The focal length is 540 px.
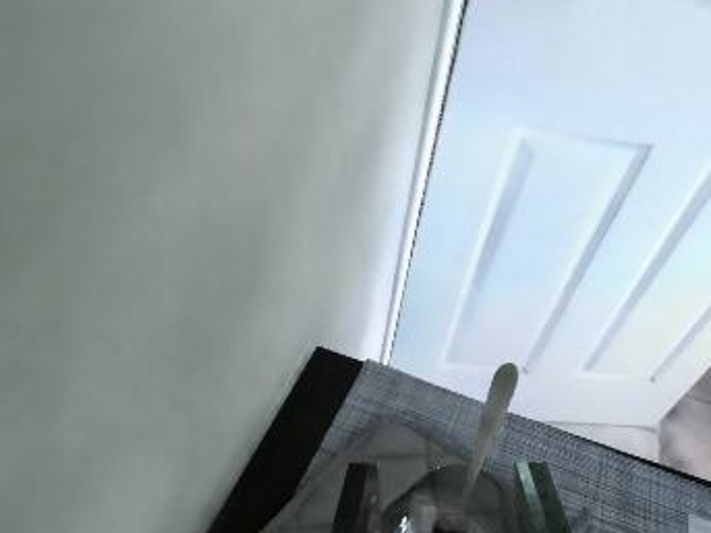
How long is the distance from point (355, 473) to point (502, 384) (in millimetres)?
197

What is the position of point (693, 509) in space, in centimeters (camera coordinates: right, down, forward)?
(30.2, 22.4, 41.9)

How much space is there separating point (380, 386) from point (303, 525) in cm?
14.9

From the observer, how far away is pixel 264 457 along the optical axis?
17.46 inches

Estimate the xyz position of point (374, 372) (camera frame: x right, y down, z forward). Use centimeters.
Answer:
(2.2, 11.3, 51.3)

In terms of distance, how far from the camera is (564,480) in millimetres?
436

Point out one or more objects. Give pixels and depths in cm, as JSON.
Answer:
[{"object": "silver fork", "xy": [452, 527], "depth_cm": 33.9}]

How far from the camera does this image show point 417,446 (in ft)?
1.449

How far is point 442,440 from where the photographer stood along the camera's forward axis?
447mm

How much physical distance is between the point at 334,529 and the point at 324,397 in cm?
39.9

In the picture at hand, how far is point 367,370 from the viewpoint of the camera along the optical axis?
514 millimetres

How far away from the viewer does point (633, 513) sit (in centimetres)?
41.4

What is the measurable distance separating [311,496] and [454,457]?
0.402ft

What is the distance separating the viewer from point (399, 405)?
48.5 centimetres

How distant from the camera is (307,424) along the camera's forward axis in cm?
46.9
